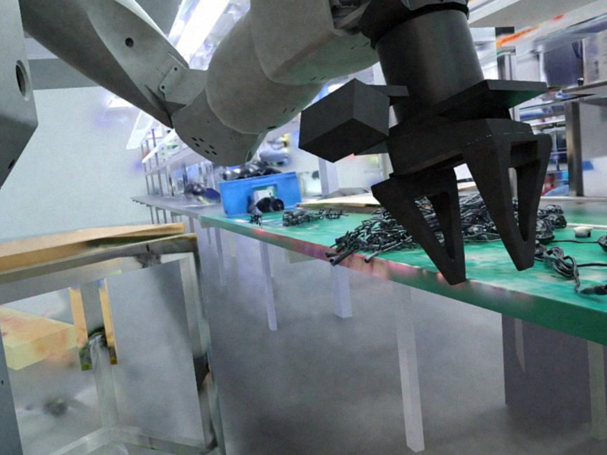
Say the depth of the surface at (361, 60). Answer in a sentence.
From the lens, the surface at (361, 60) is about 0.469 m away.
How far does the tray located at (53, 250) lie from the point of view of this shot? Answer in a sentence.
The distance from the camera to the tray located at (53, 250) is 1.375 m.
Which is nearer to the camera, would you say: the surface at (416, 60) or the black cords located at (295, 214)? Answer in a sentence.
Comparing how far the surface at (416, 60) and the black cords located at (295, 214) are from the camera, the nearer is the surface at (416, 60).
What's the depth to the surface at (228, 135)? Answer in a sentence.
From where the picture was taken, the surface at (228, 135) is about 0.687 m away.
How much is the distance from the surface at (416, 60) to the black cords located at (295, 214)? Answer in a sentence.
The vector from the surface at (416, 60) to the black cords located at (295, 214) has a length of 1.431 m.
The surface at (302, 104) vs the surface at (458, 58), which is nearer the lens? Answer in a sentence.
Depth-wise, of the surface at (302, 104) and the surface at (458, 58), the nearer is the surface at (458, 58).
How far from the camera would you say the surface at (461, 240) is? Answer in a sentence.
The distance between the camera and the surface at (461, 240) comes out to 0.382 m.
